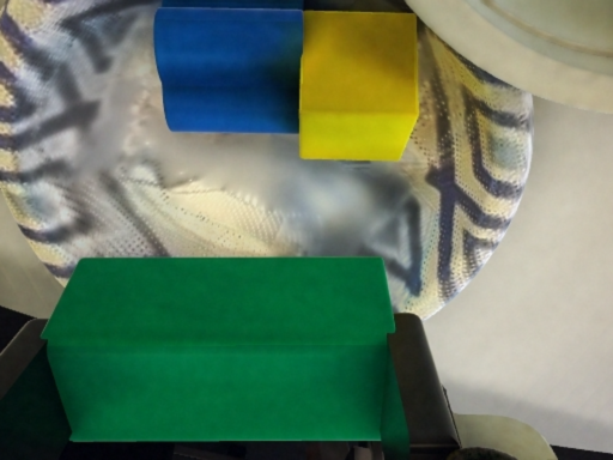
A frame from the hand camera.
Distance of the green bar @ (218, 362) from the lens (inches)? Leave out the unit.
4.0
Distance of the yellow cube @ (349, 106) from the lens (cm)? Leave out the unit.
15.1
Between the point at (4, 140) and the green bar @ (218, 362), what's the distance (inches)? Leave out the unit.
4.0
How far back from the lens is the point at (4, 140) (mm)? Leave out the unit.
163
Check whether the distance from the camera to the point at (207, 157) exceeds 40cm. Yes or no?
No.
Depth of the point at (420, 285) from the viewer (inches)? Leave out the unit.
7.7
